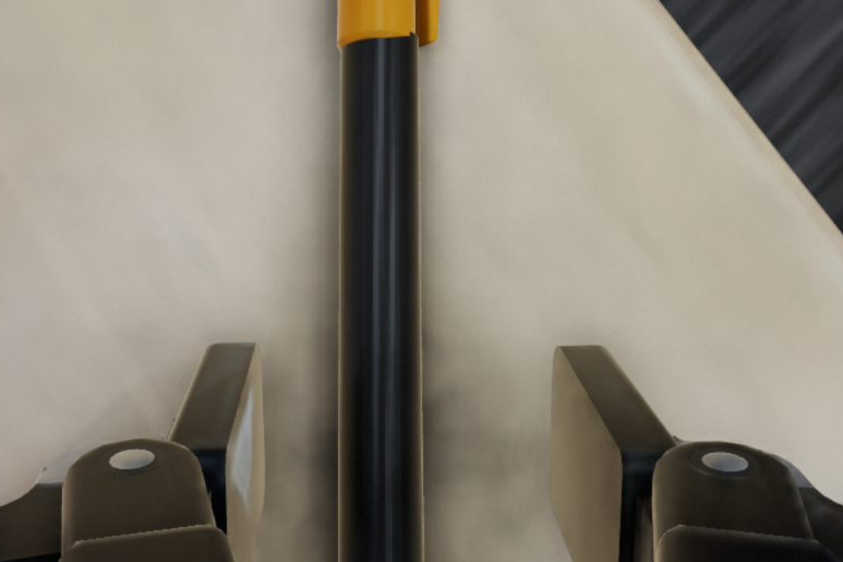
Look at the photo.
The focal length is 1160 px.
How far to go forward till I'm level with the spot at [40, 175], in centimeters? 2 centimeters
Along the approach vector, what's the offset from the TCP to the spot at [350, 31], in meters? 0.02 meters
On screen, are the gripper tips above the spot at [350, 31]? No
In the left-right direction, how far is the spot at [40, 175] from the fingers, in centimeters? Left: 5 centimeters
